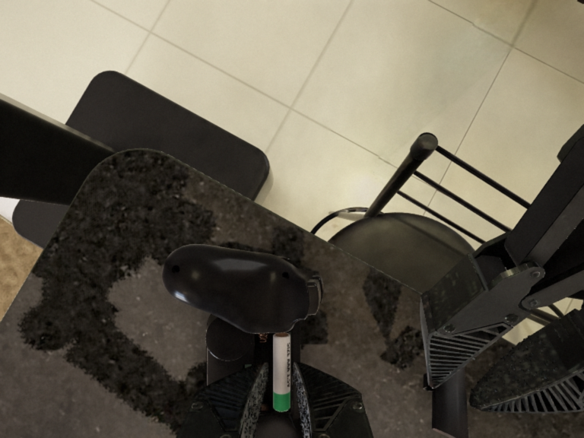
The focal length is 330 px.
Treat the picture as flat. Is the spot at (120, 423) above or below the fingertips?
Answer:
below
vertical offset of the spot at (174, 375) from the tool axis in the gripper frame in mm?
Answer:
down 22 mm
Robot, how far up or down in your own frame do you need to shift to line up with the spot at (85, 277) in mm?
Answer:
up 46 mm
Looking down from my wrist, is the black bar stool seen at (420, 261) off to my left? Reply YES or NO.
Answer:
NO
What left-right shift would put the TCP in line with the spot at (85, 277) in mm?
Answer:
left 142 mm
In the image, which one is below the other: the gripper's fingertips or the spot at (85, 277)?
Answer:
the gripper's fingertips
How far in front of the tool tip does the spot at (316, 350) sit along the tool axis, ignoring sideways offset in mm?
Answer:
37 mm
